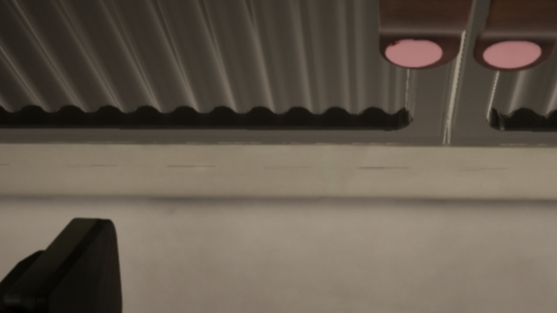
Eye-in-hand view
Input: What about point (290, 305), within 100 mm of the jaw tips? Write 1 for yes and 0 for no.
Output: 0
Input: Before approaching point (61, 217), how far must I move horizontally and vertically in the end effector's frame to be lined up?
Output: You'd move 10.8 cm left and 5.0 cm down.
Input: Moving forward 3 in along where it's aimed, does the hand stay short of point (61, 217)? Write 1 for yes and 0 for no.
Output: 1
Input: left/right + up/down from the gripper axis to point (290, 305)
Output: It's 2.6 cm left and 7.5 cm down.
